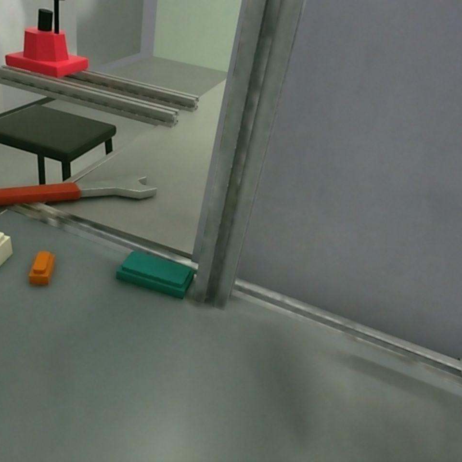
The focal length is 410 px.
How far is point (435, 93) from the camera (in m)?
0.267
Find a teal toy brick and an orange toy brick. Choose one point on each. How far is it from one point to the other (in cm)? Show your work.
Teal toy brick: pixel (136, 263), depth ≈ 37.0 cm
Orange toy brick: pixel (36, 276), depth ≈ 35.0 cm
Difference across the image ≈ 8.3 cm
Depth difference = 37.0 - 35.0 = 2.0 cm
Distance = √(difference across the image² + depth difference²) = √(8.3² + 2.0²) = 8.5 cm
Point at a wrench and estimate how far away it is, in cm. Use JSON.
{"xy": [25, 194], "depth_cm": 45.4}
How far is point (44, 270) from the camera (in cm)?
35.2
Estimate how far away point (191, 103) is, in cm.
81.1
